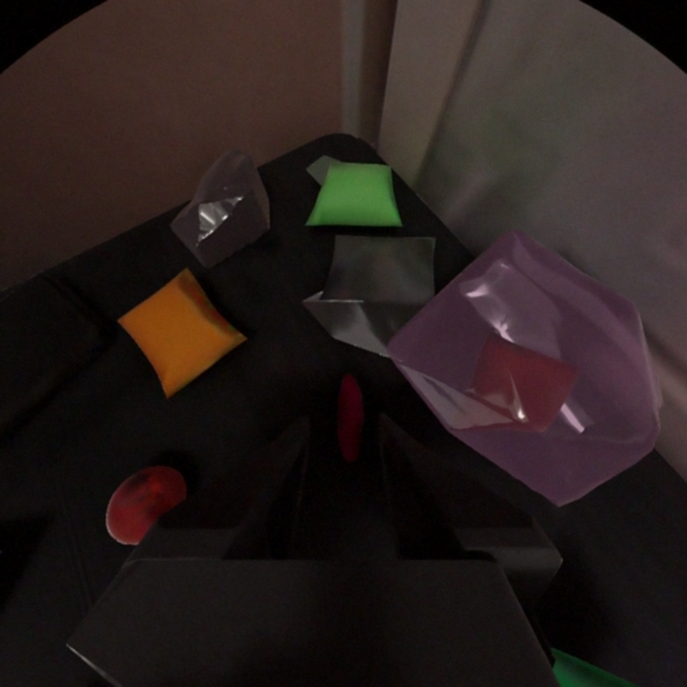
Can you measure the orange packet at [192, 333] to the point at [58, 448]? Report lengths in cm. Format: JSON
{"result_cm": 11.3}
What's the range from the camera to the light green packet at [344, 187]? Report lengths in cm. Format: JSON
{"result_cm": 15.4}
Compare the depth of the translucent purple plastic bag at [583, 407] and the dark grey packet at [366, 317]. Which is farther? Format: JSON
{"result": "dark grey packet"}
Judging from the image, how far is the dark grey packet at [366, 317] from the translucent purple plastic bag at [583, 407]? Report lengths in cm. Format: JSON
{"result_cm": 11.5}
